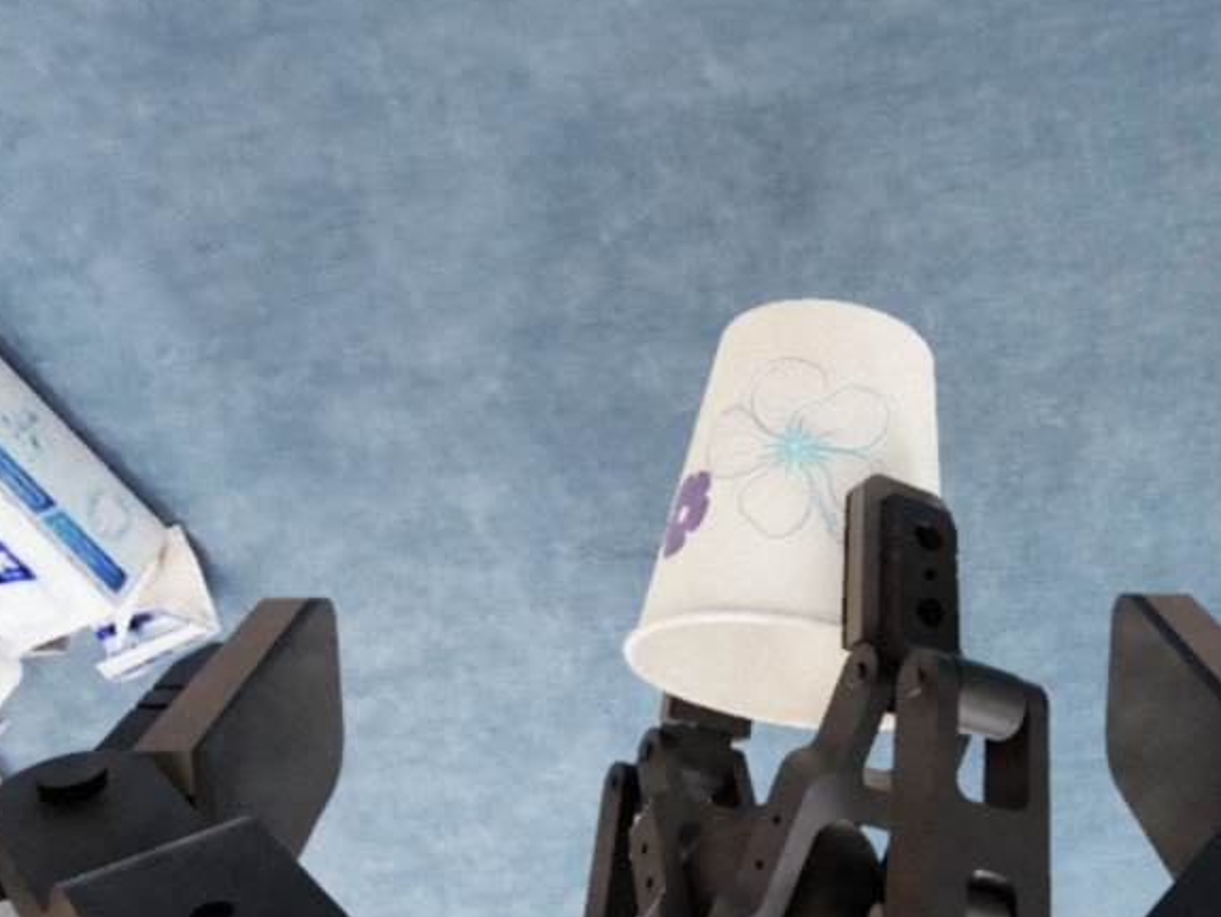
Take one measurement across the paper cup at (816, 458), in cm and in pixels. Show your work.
True size ≈ 10.4 cm
Edges: (736, 714), (865, 306)
Size in pixels = √((865 − 736)² + (714 − 306)²) = 428 px
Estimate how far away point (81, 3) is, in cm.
37.9
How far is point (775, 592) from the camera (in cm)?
26.0
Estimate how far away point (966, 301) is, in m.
0.420
